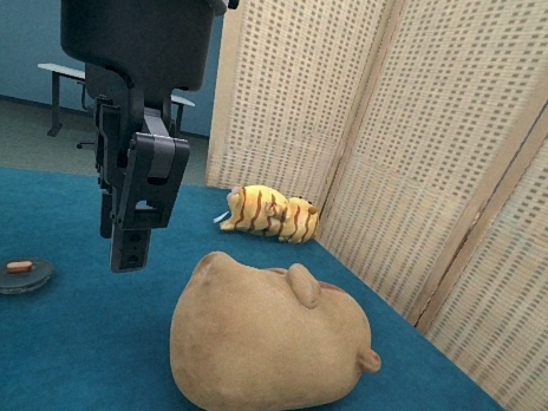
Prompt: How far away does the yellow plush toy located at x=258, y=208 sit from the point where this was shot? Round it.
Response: 58 cm

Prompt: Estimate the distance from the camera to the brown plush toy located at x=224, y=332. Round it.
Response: 21 cm

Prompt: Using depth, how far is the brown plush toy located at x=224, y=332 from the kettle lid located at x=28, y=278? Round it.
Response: 28 cm

